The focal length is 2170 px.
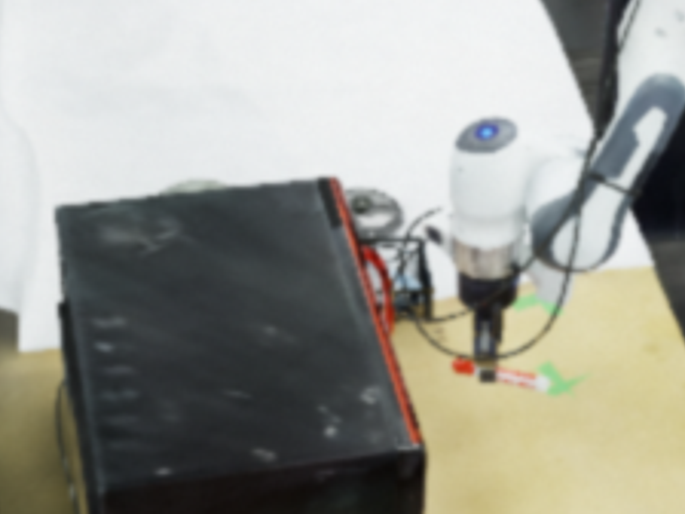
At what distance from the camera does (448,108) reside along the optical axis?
128.81 inches

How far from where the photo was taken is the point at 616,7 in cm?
374.3

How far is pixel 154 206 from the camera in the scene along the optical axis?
2.61 metres

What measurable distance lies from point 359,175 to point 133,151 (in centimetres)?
33.3

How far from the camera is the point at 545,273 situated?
2.50m

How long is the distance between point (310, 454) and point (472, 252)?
33.6 cm

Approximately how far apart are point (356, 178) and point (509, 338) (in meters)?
0.40

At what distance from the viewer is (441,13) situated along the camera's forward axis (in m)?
3.47

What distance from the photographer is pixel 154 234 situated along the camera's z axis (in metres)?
2.57

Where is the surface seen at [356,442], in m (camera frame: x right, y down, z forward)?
(0.015, 0.197, 2.310)

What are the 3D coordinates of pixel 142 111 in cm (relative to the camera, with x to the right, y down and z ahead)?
(-29.8, -21.7, 326.0)

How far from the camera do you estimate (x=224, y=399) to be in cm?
235.8

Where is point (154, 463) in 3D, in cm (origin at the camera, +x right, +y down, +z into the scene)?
(-19.5, 21.5, 228.3)

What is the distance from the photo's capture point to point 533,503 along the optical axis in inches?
103.79

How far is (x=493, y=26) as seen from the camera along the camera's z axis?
11.311 feet
